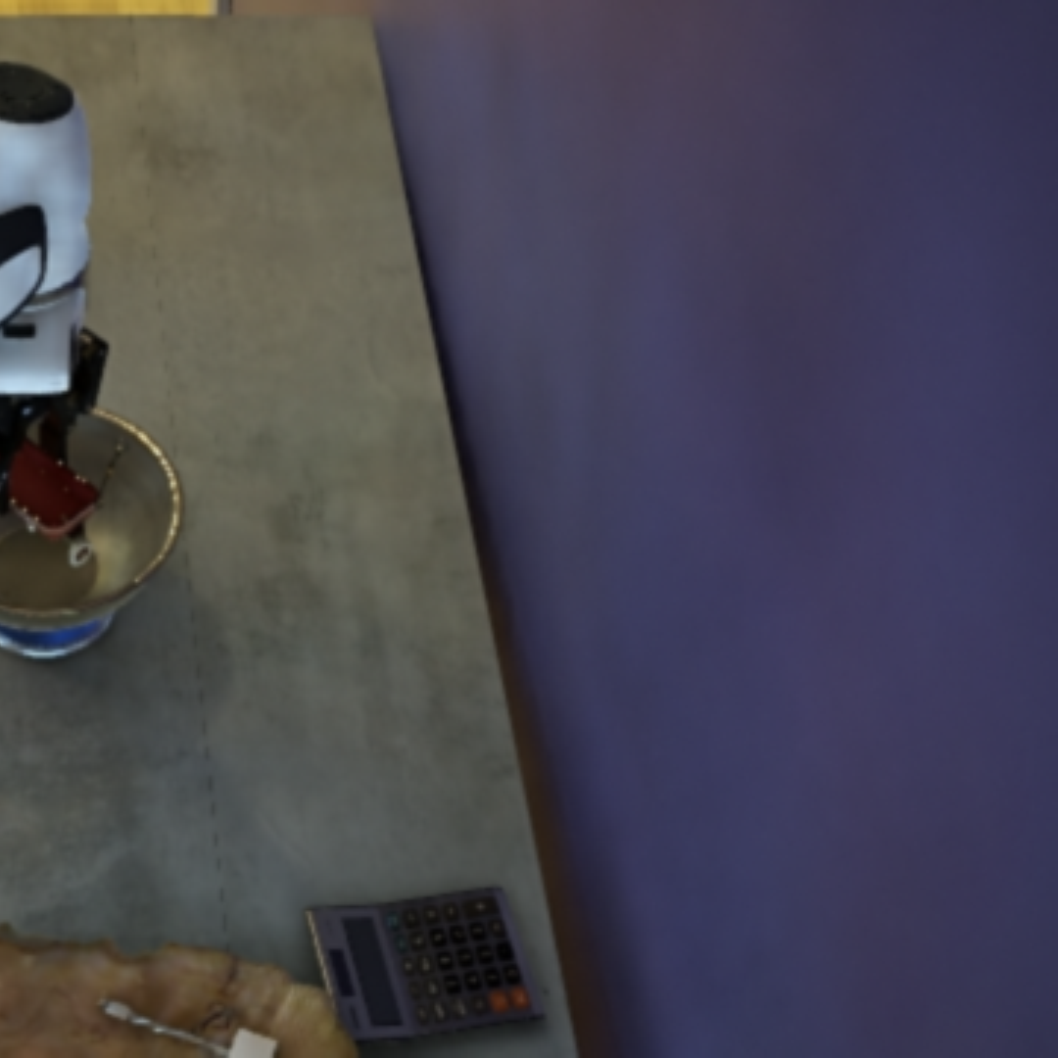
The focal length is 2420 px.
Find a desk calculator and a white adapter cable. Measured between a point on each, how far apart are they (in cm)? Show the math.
Desk calculator: at (383, 974), depth ≈ 159.4 cm
White adapter cable: at (257, 1050), depth ≈ 152.6 cm
Gap across the image ≈ 8.9 cm
Depth gap = 159.4 - 152.6 = 6.8 cm
Distance = √(gap across the image² + depth gap²) = √(8.9² + 6.8²) = 11.2 cm
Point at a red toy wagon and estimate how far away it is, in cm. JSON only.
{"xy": [36, 486], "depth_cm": 169.7}
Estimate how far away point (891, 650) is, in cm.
111.5
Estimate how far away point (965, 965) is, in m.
1.055
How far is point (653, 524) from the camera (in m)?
1.470
